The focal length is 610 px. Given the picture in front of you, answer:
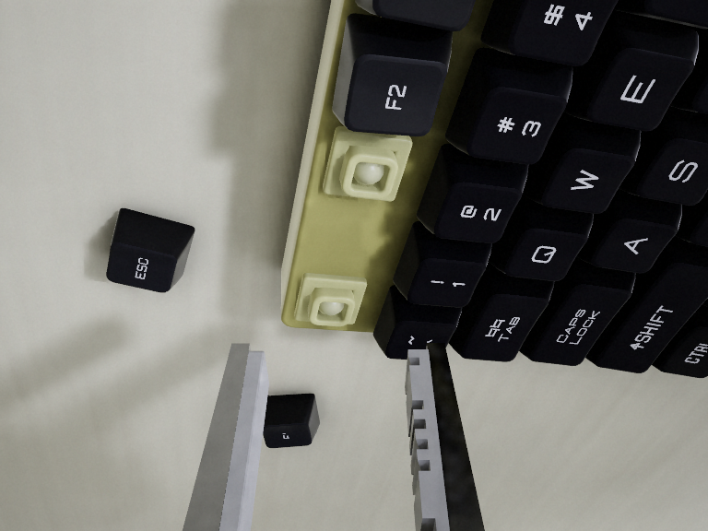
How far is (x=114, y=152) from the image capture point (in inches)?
5.39

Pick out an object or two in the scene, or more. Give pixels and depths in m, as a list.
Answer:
- black esc keycap (137, 236): 0.144 m

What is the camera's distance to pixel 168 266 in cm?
14.8

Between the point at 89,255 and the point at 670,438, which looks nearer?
the point at 89,255

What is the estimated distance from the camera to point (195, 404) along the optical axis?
20.2 centimetres

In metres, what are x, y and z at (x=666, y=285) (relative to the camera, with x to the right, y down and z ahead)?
(0.071, 0.005, 0.139)

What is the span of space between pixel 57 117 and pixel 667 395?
200 mm

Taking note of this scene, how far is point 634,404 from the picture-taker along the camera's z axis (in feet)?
0.69

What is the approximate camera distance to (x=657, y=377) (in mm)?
199

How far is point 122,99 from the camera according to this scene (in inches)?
5.05

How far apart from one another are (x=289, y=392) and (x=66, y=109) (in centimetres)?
10.9

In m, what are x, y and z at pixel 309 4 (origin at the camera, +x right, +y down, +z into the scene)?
(-0.008, -0.050, 0.116)

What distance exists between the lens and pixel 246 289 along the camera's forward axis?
0.17m

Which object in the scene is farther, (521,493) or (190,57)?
(521,493)

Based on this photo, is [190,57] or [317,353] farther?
[317,353]

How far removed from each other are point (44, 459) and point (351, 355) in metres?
0.12

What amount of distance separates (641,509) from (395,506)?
10.6 cm

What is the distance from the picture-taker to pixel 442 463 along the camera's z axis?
0.335 ft
